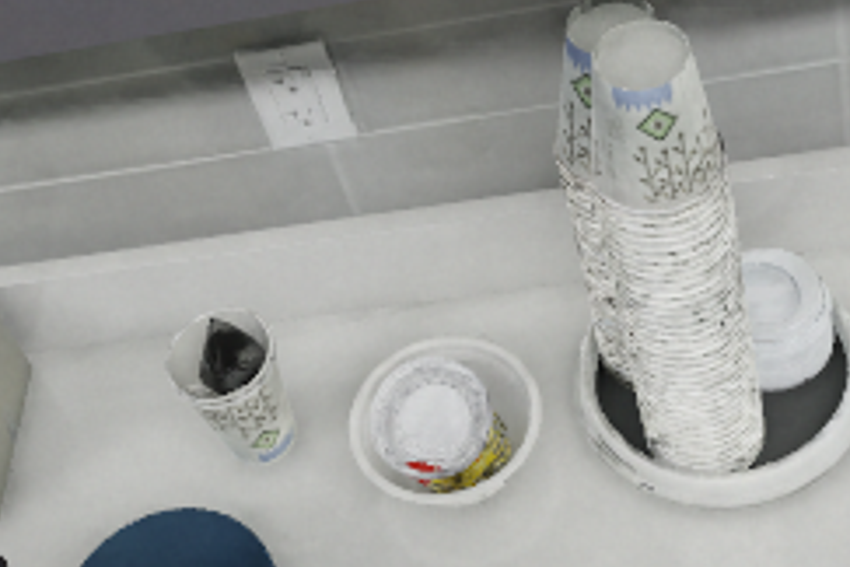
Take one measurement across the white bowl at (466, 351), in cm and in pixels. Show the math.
Actual size ≈ 15.4 cm
Edge pixels: (349, 421), (542, 421)
Apparent size = 542 - 349 = 193 px
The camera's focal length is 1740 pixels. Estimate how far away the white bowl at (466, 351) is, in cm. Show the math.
Depth = focal length * actual size / apparent size = 1740 * 15.4 / 193 = 138.8 cm
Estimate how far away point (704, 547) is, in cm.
129.7
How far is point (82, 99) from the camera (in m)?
1.382
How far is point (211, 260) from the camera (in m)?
1.491
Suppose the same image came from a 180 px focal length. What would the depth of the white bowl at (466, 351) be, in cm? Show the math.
Depth = focal length * actual size / apparent size = 180 * 15.4 / 193 = 14.4 cm
